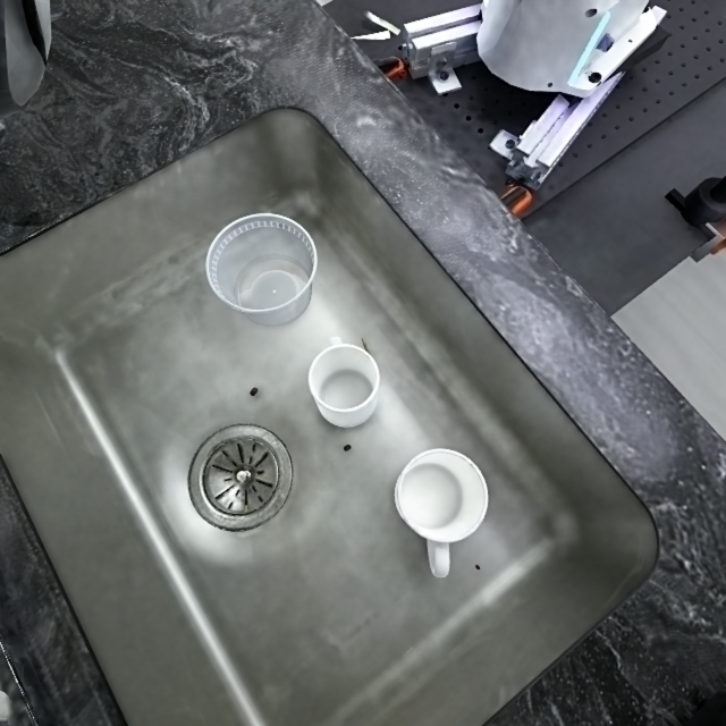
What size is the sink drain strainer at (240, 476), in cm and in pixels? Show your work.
Physical size ≈ 8.1 cm
Edges: (213, 504), (268, 449)
Size in the image = √((268 - 213)² + (504 - 449)²) = 78 px
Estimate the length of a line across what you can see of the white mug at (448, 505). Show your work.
Physical size ≈ 7.6 cm
Edges: (410, 527), (486, 485)
Size in the image = √((486 - 410)² + (527 - 485)²) = 87 px
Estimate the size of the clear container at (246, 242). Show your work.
Physical size ≈ 11.8 cm
Edges: (217, 234), (310, 295)
Size in the image = √((310 - 217)² + (295 - 234)²) = 111 px
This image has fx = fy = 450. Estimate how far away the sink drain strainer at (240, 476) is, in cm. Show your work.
Distance from the camera = focal length × physical size / size in the image = 450 × 8.1 / 78 = 46.7 cm
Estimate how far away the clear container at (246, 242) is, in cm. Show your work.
Distance from the camera = focal length × physical size / size in the image = 450 × 11.8 / 111 = 47.8 cm
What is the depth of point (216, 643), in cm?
43.8
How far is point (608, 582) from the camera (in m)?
0.36
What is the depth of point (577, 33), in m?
0.47
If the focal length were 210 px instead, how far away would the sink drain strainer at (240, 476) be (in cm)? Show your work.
Distance from the camera = focal length × physical size / size in the image = 210 × 8.1 / 78 = 21.8 cm
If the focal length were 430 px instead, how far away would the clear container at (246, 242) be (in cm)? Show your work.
Distance from the camera = focal length × physical size / size in the image = 430 × 11.8 / 111 = 45.7 cm
